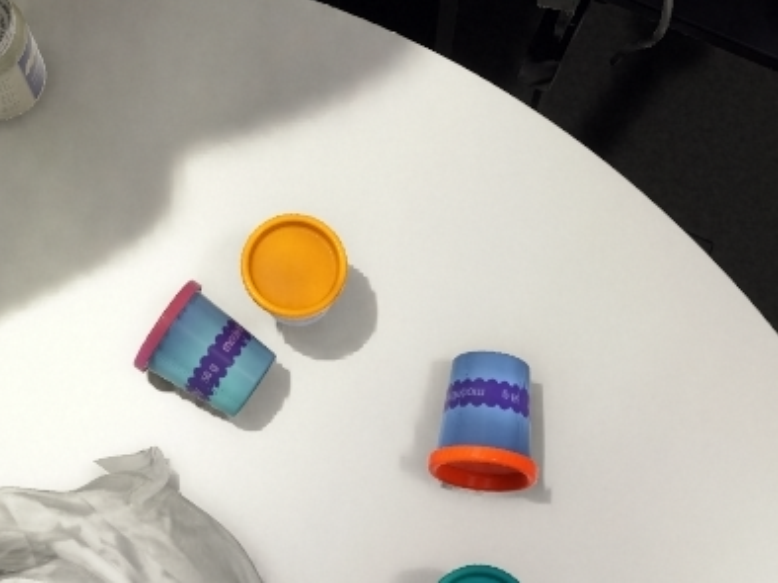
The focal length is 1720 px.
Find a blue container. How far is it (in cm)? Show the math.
Position in the image: (224, 368)
Endpoints: (170, 327), (256, 385)
Apparent size = √((256 - 170)² + (385 - 327)²) = 104 px
Real size ≈ 4.9 cm
Distance from the camera = focal length × real size / apparent size = 1720 × 4.9 / 104 = 81.0 cm
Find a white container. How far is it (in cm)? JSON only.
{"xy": [12, 93], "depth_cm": 86.9}
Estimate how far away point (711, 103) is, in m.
1.65
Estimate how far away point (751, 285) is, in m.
1.59
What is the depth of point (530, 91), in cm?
165.6
